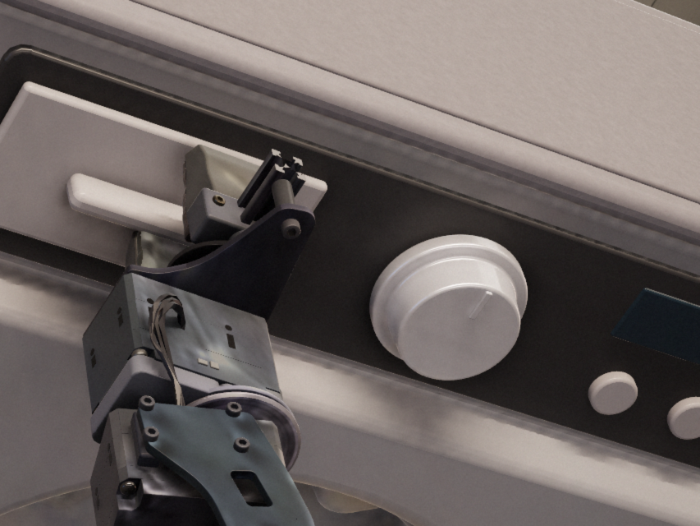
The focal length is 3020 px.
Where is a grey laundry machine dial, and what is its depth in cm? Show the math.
Pixel: (448, 320)
Opposite edges: (399, 358), (507, 249)
Apparent size = √((507 - 399)² + (358 - 249)²) = 153 px
True size ≈ 4.7 cm
Depth = focal length · true size / apparent size = 3020 · 4.7 / 153 = 92.8 cm
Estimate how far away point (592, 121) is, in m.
0.962
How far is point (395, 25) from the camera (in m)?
0.943
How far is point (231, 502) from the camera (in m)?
0.760
